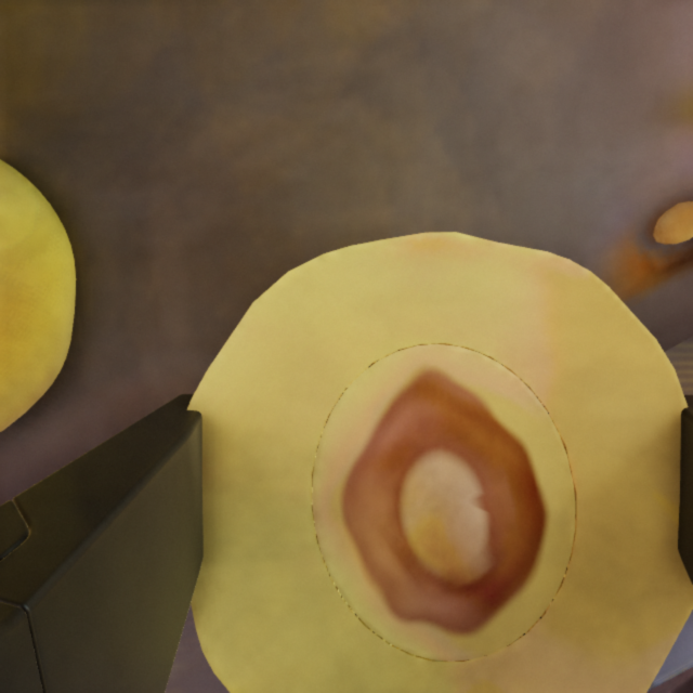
The z-distance from the camera to pixel (x=644, y=625) is 102 mm.
Between pixel (x=249, y=395) and pixel (x=63, y=252), the one that lies farther from the camera is pixel (x=63, y=252).
Of pixel (x=446, y=469) and pixel (x=61, y=510), the one farther from the camera is pixel (x=446, y=469).
Relative to the camera, pixel (x=506, y=638) sits at a depth of 102 mm.
Measured in 3D, the distance from pixel (x=61, y=510) to pixel (x=310, y=671) is 43 mm.
